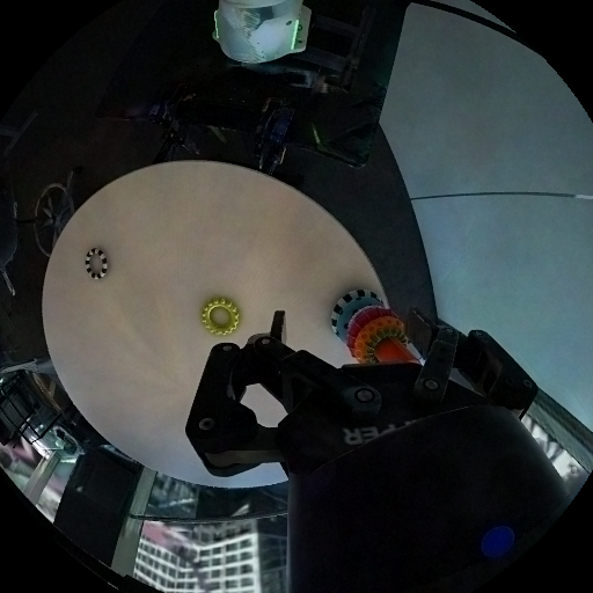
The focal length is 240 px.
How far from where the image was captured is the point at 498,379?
0.227 feet

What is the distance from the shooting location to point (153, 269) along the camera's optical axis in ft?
1.208

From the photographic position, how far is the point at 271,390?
0.111m

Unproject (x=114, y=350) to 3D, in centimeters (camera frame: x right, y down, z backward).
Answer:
(-40.1, 11.8, -40.4)

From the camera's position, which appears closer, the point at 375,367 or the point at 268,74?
the point at 375,367

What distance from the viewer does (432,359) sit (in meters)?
0.084

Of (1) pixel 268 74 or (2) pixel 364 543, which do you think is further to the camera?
(1) pixel 268 74

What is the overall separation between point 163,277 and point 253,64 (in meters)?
0.455

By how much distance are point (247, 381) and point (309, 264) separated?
1.011 ft

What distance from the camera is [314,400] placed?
79 mm

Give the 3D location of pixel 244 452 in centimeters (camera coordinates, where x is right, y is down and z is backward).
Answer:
(-1.7, 5.0, -6.4)

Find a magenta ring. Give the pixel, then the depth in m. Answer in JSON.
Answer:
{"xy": [356, 327], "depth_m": 0.337}

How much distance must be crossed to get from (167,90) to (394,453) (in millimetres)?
540

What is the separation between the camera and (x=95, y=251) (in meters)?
0.331

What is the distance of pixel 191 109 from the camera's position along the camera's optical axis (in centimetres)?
32.7

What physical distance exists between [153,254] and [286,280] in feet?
0.800

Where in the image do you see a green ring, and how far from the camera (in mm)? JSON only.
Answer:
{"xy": [375, 339], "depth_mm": 307}

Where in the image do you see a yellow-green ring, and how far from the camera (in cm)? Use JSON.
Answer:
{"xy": [205, 313], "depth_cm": 39.4}

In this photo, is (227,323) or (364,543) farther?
(227,323)

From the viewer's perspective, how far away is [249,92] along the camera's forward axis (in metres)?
0.322
